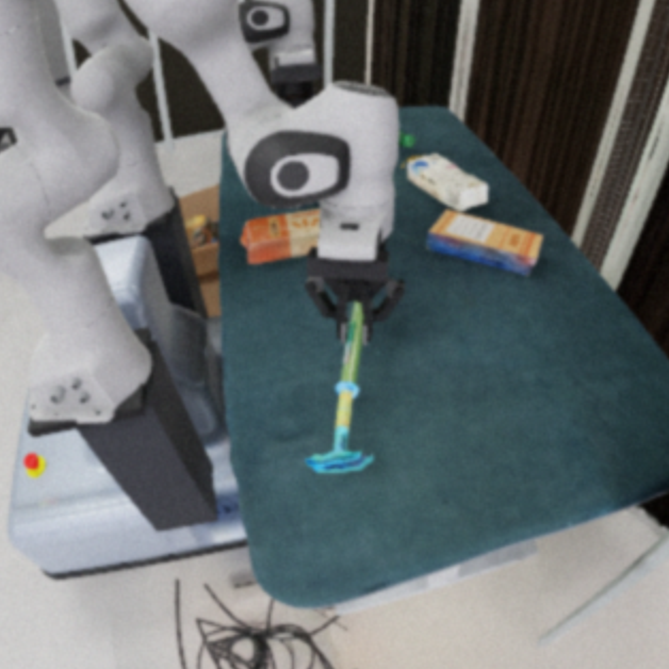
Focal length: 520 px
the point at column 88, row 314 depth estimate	0.64 m
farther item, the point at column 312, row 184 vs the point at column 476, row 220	the point at column 476, row 220
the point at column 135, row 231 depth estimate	1.07 m
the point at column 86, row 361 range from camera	0.68 m
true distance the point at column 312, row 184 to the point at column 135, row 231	0.69 m
